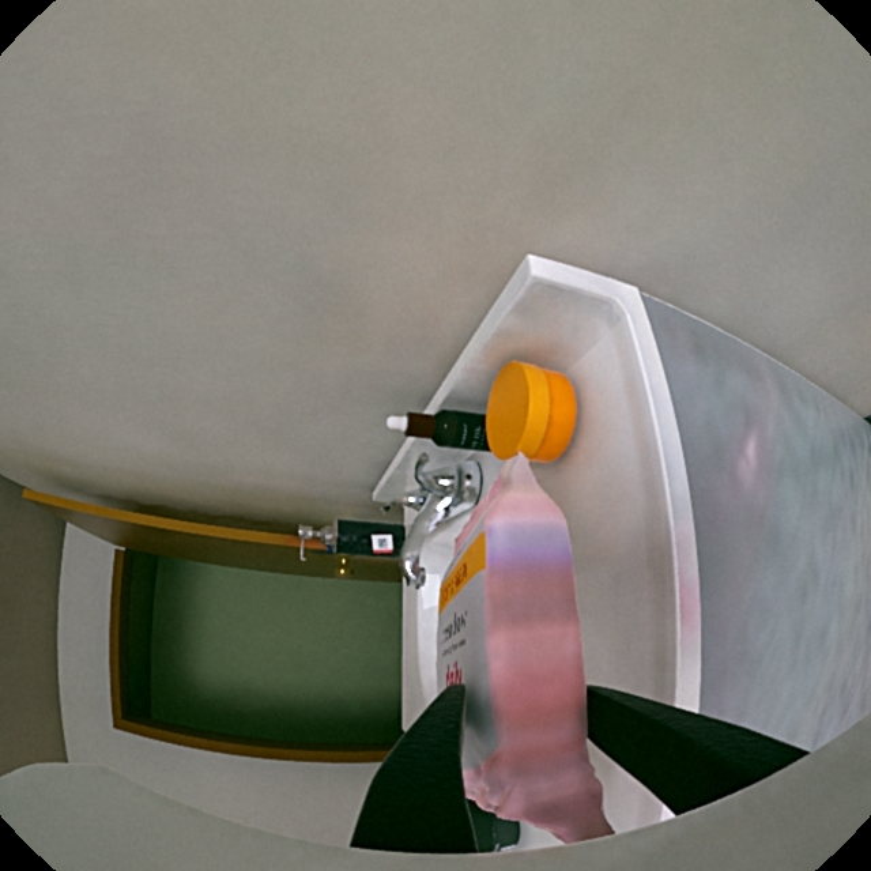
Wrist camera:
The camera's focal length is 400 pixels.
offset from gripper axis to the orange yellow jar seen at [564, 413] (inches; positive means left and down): -2, -6
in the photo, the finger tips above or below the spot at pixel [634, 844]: above
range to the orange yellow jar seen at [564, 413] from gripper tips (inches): 7
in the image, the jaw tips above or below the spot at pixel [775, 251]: below
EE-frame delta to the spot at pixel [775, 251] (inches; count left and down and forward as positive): -8, -9, 0
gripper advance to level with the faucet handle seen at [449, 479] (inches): 11
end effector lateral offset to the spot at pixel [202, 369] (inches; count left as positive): 11
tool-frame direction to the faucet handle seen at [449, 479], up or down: up
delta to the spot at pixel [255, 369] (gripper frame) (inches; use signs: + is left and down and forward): 8, -9, 8
